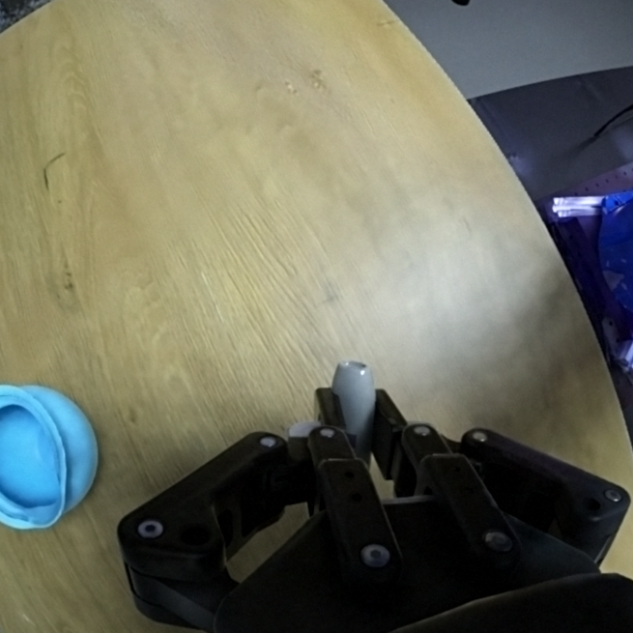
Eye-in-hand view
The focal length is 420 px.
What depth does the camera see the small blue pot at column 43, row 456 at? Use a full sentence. Along the camera's viewing axis, the small blue pot at column 43, row 456 is 11.3in out.
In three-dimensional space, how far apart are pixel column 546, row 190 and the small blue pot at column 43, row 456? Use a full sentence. The segment joining pixel column 546, row 190 and the small blue pot at column 43, row 456 has a length of 26.0in.
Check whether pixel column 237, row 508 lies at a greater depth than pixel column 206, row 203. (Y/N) N.
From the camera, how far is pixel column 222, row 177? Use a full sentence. Along the camera's viewing axis, pixel column 222, row 177 is 12.8in out.
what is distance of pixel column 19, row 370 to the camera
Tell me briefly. The scene depth at pixel column 19, row 370 is 11.8in.
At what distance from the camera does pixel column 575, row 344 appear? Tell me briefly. The depth of pixel column 575, row 344 is 12.3in.
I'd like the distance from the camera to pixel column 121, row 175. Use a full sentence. Seen from the camera, pixel column 121, row 175 lies at a depth of 12.8in.
